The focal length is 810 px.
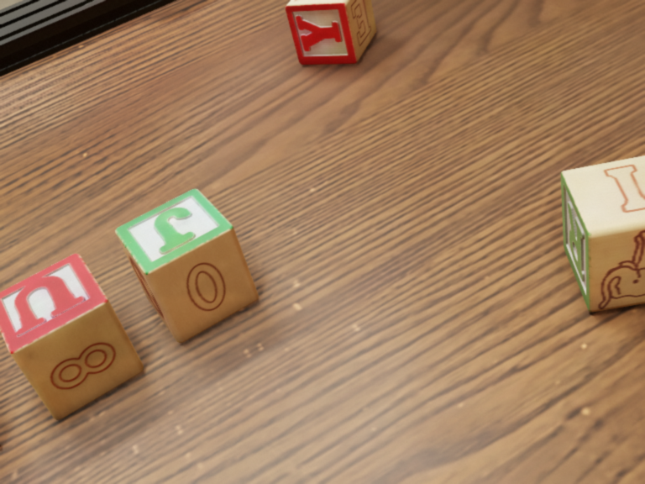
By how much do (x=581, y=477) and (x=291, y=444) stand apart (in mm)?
73

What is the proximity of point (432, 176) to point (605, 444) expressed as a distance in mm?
125

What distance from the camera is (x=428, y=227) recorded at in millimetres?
271

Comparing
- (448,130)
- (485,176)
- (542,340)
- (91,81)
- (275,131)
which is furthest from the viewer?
(91,81)

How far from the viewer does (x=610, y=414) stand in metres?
0.201

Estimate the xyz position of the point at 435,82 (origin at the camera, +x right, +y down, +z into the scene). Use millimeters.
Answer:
(48, -67, 343)

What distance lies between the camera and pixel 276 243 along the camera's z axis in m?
0.283

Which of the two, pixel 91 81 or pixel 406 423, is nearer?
pixel 406 423

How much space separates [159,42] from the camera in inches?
17.34

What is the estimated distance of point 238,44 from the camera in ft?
1.363

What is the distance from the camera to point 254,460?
214mm

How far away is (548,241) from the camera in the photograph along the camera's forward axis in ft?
0.831

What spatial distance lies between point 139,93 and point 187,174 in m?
0.088

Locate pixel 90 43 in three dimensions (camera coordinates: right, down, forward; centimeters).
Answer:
(-13.2, -11.3, 46.1)

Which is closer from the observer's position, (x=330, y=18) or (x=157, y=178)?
(x=157, y=178)

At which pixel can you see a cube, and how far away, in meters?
[176,256], 0.238 meters

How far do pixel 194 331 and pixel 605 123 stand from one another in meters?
0.164

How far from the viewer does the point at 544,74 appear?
32.9 centimetres
